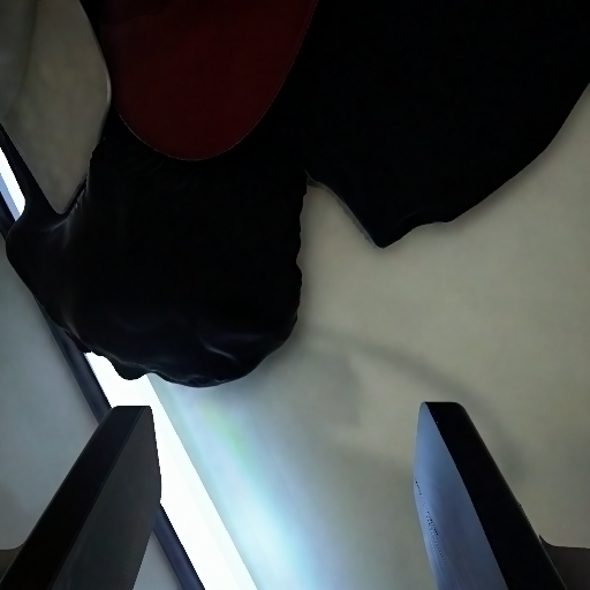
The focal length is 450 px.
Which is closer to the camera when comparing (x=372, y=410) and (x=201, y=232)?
(x=201, y=232)

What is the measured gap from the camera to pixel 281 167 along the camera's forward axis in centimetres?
22.5

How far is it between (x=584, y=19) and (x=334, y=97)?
8.9 cm

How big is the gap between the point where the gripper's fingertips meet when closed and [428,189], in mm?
142

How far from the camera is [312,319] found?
26.6cm

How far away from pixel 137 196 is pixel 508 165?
0.179 m

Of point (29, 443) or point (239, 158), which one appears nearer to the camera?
point (239, 158)

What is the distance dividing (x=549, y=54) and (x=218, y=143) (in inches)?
5.05

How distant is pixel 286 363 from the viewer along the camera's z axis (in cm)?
28.9

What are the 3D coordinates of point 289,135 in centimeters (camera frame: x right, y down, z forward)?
(-0.2, -7.7, 21.5)

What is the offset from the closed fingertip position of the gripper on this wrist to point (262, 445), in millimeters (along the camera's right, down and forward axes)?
(-22, 82, 242)

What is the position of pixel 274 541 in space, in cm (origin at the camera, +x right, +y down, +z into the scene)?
(-1.6, 19.2, 35.0)

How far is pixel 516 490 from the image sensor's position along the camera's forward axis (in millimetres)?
220

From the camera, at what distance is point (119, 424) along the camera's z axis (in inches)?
2.80

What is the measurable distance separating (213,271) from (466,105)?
14.0 cm

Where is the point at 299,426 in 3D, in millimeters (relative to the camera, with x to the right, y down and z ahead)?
(3, 88, 298)

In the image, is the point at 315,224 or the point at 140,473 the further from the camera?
the point at 315,224

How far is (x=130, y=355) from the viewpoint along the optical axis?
0.940 feet

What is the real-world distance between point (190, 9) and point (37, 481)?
323 millimetres

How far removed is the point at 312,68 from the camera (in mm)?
190

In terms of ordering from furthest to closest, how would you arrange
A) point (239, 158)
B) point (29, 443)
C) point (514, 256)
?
1. point (29, 443)
2. point (239, 158)
3. point (514, 256)

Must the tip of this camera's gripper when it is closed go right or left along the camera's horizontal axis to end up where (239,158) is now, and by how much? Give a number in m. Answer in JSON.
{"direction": "left", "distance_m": 0.026}

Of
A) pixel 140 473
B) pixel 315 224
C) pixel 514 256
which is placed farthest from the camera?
pixel 315 224

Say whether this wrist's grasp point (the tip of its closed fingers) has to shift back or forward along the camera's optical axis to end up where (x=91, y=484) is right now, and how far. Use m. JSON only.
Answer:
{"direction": "back", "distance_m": 0.025}

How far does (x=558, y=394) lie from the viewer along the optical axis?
0.197 meters

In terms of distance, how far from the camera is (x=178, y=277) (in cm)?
24.3

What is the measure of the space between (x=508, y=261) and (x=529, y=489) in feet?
0.370
